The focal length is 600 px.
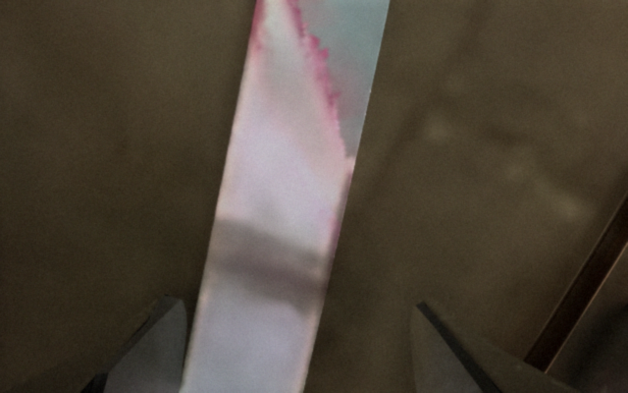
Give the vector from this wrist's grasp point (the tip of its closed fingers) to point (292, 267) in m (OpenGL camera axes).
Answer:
(-0.001, 0.004, -0.015)

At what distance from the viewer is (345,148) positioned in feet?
0.505

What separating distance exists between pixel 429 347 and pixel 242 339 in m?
0.054

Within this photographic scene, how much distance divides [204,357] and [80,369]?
65 mm

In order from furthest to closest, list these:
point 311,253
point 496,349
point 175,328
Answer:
1. point 311,253
2. point 175,328
3. point 496,349

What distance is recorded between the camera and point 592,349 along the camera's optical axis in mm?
163

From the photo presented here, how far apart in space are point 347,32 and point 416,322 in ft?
0.239

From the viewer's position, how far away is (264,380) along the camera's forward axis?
0.160m

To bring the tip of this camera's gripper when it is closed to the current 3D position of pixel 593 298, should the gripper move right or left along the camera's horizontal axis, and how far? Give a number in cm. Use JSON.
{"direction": "right", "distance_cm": 7.7}

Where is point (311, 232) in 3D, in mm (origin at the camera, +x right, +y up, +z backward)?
(-1, -9, -156)

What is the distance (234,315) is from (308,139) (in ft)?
0.164

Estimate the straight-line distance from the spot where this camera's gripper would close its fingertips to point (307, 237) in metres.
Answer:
0.019

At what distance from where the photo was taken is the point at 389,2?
0.494 feet

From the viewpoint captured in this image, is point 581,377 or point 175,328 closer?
point 175,328

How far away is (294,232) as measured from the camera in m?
0.156

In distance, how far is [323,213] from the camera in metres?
0.156

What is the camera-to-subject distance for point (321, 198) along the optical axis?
15.5cm

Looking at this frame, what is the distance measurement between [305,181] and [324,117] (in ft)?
0.055

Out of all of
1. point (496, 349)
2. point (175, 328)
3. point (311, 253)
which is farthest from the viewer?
point (311, 253)

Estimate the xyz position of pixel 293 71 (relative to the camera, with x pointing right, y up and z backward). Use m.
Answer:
(-0.005, 0.031, -0.152)

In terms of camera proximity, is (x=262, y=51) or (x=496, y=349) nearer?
(x=496, y=349)

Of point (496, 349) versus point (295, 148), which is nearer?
point (496, 349)

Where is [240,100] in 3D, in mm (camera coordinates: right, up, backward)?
(-18, 24, -152)

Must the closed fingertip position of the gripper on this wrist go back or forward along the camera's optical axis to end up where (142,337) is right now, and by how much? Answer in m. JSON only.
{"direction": "back", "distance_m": 0.034}

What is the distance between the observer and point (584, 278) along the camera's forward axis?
15.7 cm

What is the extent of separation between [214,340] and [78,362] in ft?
0.201

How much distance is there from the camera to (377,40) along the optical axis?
15.1 cm
